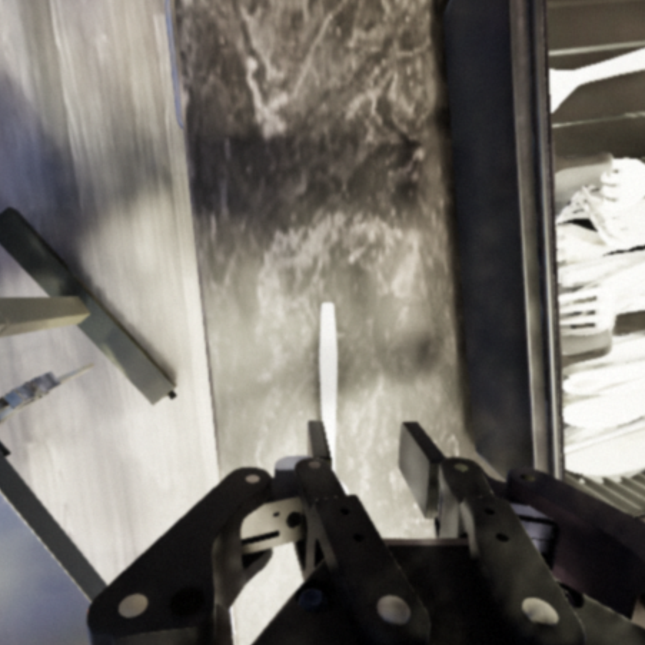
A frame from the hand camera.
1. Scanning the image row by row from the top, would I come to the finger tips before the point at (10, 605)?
Yes.
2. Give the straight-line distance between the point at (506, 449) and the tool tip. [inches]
About 4.1 inches.
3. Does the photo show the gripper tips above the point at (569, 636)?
Yes.
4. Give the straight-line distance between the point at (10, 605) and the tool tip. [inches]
About 12.3 inches.
